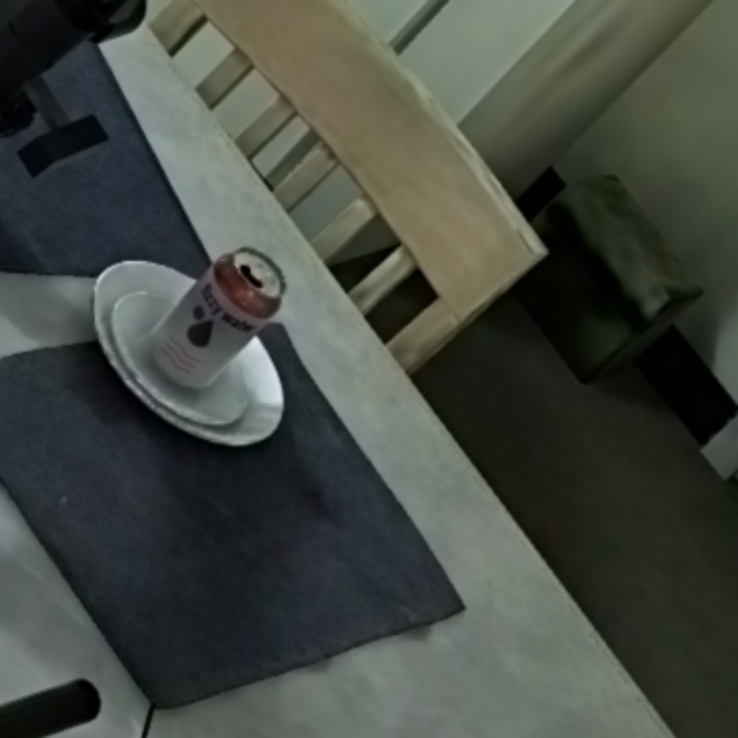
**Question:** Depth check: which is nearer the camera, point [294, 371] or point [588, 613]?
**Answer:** point [294, 371]

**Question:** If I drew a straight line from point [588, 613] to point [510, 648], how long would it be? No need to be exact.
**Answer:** 5ft

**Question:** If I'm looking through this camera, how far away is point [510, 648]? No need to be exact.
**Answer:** 11ft

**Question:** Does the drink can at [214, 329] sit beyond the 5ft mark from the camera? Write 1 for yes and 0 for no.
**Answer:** 1

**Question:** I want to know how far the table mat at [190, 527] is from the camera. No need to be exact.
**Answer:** 11ft

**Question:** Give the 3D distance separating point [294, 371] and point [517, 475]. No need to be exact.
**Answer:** 5ft

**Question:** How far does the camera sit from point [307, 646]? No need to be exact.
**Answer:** 11ft

